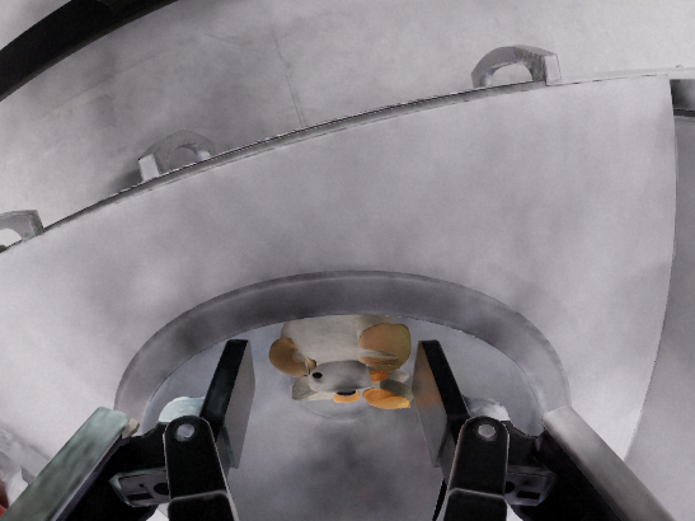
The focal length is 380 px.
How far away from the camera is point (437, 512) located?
80mm

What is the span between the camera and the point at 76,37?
0.343m

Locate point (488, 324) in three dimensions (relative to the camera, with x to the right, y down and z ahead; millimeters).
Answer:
(37, 17, 94)

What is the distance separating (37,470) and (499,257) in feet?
0.635

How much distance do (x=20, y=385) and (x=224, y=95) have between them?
449 mm

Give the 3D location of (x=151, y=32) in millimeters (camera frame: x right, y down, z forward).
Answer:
(-268, -317, 415)

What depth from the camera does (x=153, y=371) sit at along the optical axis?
95 mm

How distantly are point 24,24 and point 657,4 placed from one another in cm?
108.2

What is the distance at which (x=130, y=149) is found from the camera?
47.4cm

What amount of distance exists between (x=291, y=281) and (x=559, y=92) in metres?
0.078

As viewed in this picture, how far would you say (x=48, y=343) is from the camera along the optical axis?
93 millimetres

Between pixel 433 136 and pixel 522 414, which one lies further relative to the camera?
pixel 522 414

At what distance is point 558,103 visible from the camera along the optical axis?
0.076m

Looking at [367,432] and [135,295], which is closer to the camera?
[135,295]

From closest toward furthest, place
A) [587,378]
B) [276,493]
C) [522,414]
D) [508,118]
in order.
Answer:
[508,118]
[587,378]
[522,414]
[276,493]

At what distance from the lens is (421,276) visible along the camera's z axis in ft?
0.291

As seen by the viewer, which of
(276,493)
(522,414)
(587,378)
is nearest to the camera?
(587,378)

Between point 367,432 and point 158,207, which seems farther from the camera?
point 367,432

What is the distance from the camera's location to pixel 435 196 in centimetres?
8.3

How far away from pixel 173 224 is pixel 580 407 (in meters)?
0.140

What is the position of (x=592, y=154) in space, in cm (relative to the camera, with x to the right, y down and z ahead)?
(6.2, -2.6, 8.0)

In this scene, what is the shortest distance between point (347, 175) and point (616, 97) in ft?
0.242

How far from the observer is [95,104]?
0.445 meters
